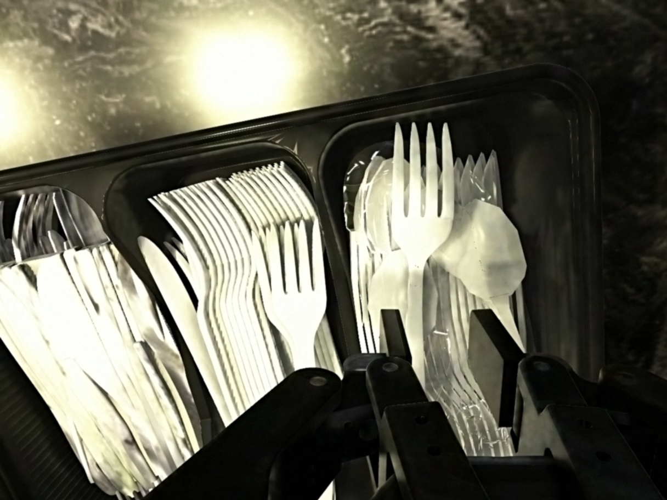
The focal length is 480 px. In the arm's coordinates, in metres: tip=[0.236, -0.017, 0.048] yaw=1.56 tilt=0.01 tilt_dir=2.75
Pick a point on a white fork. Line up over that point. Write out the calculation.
White fork: pixel (419, 238)
Spot straight below the gripper: (412, 280)
Error right in the picture ~ 0.001 m
Error up in the picture ~ 0.022 m
Picture right, in the arm's axes = (cos(yaw), sin(yaw)) = (cos(1.56), sin(1.56)) = (0.011, 1.000)
Picture up, in the arm's axes = (-sin(yaw), cos(yaw)) = (-1.000, 0.011)
Move = error right * picture right + error up * picture up = 0.001 * (0.011, 1.000) + 0.022 * (-1.000, 0.011) = (-0.022, 0.001) m
Goal = tip + move = (0.236, -0.017) + (-0.022, 0.001) = (0.214, -0.016) m
Distance to move = sqrt((-0.022)**2 + 0.001**2) = 0.022 m
Already lined up (within 0.02 m)? 0.022 >= 0.02, so no
